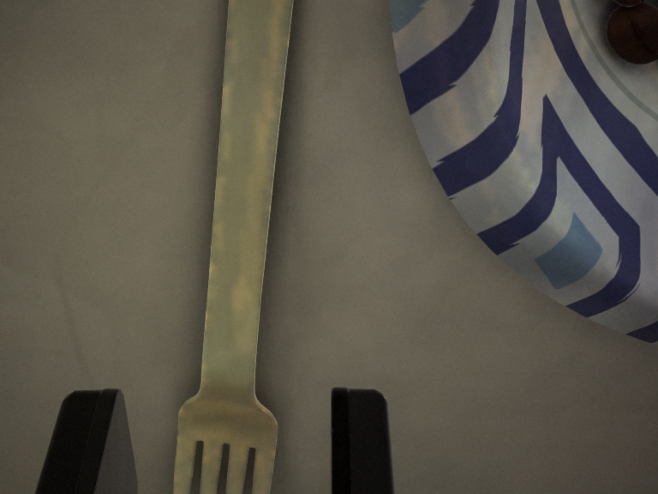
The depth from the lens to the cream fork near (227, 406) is 190 mm.
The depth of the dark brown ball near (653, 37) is 133 mm.
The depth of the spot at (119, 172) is 159 mm.
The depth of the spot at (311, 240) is 168 mm.
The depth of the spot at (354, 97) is 148 mm.
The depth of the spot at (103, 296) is 178 mm.
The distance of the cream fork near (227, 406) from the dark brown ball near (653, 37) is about 114 mm.
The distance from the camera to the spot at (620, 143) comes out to 134 mm.
